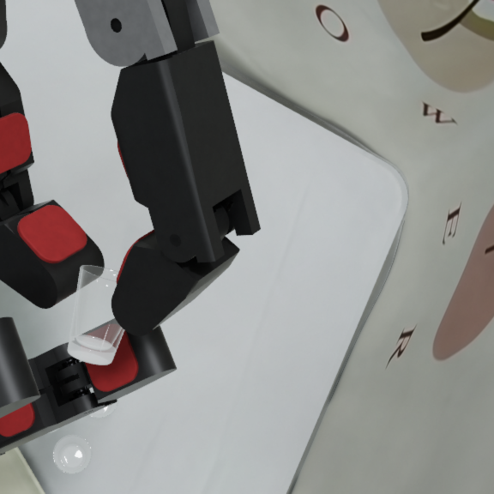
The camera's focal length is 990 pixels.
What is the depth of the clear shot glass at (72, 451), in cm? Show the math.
Actual span ≈ 3.3 cm
Opposite edges: (72, 435), (72, 474)
Apparent span = 474 - 435 = 39 px
Depth = focal length * actual span / apparent span = 990 * 3.3 / 39 = 83.8 cm
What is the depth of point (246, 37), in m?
0.965
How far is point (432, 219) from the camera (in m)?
0.889
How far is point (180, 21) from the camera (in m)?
0.415
